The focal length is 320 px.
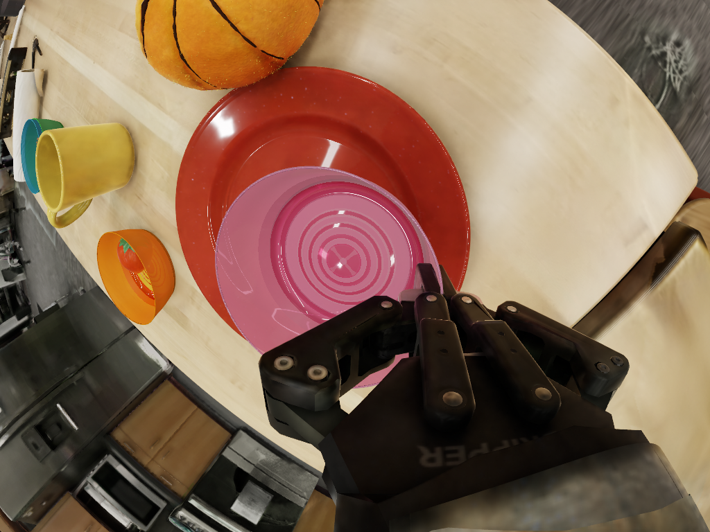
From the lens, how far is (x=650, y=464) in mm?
26

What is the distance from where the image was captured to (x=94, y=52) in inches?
9.83

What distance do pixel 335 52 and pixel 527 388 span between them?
240 millimetres

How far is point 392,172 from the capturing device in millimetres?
220

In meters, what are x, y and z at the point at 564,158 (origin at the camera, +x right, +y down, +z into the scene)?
(0.151, -0.078, 0.187)

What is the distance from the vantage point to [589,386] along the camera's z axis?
78 mm

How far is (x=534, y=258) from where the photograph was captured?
0.22 m

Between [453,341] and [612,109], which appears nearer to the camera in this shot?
[453,341]

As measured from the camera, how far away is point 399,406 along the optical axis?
0.07 m

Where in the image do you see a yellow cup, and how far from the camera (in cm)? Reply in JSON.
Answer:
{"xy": [72, 153], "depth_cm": 20.6}

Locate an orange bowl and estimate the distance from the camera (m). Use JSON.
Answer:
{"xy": [136, 295], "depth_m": 0.354}

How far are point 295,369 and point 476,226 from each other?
0.19m

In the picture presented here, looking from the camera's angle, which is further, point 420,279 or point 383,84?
point 383,84

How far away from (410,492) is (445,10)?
10.12 inches

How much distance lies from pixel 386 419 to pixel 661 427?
45.2 cm

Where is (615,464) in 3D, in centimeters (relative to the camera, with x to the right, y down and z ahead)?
(3.5, 2.7, 2.7)

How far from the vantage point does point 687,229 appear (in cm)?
17.4

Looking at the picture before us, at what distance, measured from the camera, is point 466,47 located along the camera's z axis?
17.7cm
